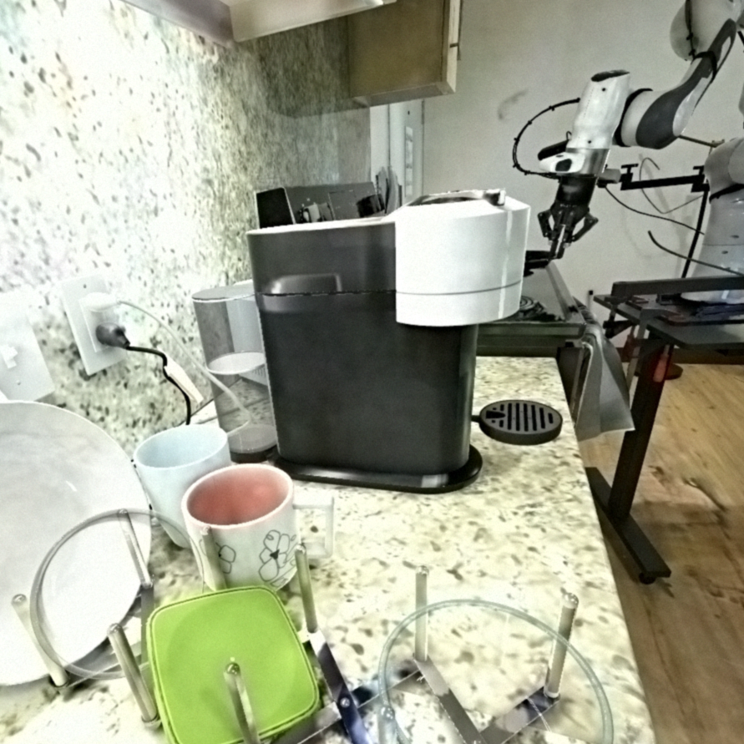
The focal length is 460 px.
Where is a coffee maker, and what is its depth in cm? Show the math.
Location: (371, 403)
Edges: (368, 488), (388, 214)
Apparent size = sqrt((388 - 368)^2 + (488 - 214)^2) = 275 px
Real size: about 29.7 cm
Depth = focal length * real size / apparent size = 460 * 29.7 / 275 = 49.7 cm
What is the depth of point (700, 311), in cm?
121.2
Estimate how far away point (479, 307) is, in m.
0.427
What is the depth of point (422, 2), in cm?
129.2
